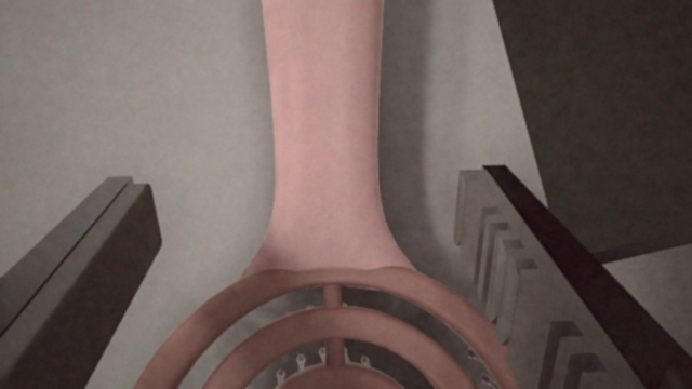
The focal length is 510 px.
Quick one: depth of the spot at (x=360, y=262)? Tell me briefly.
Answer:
It's 0.090 meters away.
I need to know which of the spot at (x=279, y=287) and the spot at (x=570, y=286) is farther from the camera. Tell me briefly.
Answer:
I think the spot at (x=279, y=287).
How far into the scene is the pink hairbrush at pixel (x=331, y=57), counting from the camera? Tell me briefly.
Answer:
It's roughly 0.091 meters from the lens.
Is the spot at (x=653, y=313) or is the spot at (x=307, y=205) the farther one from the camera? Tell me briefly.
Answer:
I think the spot at (x=653, y=313).
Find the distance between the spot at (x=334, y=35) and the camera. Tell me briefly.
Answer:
Maybe 0.091 meters.
